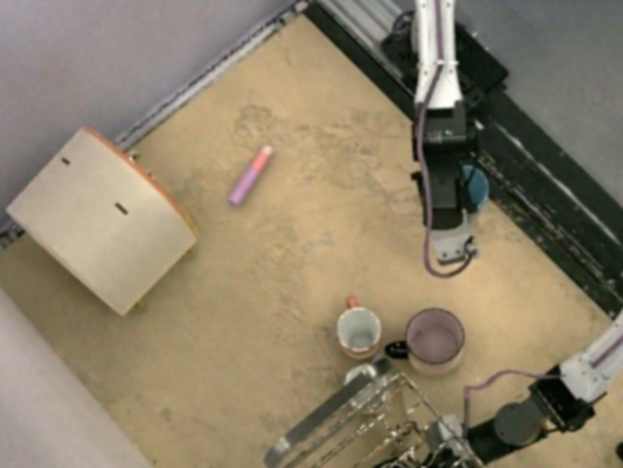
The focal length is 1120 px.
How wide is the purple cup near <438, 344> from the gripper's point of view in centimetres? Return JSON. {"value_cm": 10}
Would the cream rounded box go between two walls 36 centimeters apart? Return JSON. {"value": true}
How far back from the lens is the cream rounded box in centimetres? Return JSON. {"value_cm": 165}
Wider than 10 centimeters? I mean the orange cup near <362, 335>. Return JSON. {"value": false}
